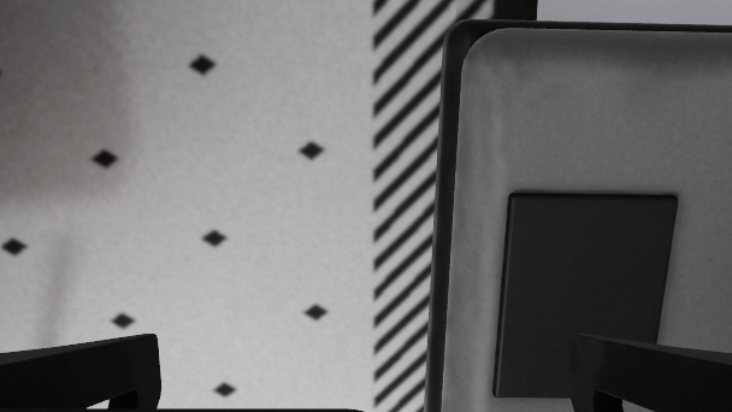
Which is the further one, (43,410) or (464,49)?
(464,49)

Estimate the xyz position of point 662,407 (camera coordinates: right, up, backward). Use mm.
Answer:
(46, -31, -105)

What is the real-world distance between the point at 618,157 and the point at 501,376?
0.739 ft

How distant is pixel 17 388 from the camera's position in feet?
0.29

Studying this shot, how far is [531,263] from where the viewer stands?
0.60 metres

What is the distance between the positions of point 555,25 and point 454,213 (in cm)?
20.5

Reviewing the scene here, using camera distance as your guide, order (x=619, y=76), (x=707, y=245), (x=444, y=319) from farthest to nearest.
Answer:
(x=444, y=319) > (x=707, y=245) > (x=619, y=76)

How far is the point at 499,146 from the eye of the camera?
577 mm

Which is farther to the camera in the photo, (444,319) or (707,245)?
(444,319)

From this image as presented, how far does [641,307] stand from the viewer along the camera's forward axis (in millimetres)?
611

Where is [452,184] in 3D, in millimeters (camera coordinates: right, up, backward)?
(86, 21, -674)

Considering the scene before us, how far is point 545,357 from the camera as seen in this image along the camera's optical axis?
2.040 feet

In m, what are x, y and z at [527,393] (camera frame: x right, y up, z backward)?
(0.152, -0.176, -0.631)

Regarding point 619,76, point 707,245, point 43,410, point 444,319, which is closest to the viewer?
point 43,410

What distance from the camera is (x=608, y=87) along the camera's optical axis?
56.3 centimetres

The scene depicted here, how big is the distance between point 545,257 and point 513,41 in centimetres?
18.9

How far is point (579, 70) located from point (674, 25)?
0.538 feet

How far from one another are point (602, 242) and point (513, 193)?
92mm

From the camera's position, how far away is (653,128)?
0.57m

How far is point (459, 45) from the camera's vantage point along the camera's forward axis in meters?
0.64

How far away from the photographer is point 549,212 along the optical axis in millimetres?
584

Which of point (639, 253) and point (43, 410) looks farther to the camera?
point (639, 253)
